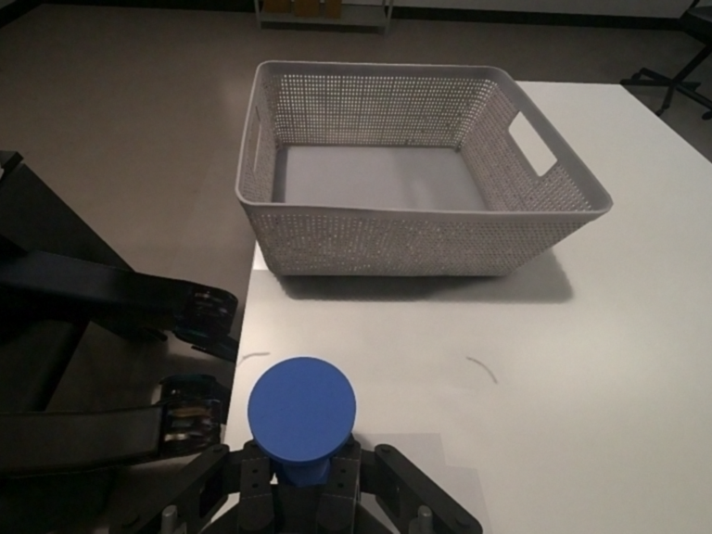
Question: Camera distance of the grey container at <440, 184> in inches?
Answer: Approximately 18in.

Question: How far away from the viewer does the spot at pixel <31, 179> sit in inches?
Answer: Approximately 18in.

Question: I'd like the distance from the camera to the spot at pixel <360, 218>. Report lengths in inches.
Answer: Approximately 10in.

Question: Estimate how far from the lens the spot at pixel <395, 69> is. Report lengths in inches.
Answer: Approximately 16in.

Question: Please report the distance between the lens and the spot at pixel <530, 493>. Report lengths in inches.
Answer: Approximately 10in.

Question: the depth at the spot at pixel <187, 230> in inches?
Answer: Approximately 48in.

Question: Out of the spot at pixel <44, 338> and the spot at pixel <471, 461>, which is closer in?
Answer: The spot at pixel <471, 461>.

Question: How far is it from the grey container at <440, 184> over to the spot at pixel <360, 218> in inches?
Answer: Approximately 10in.

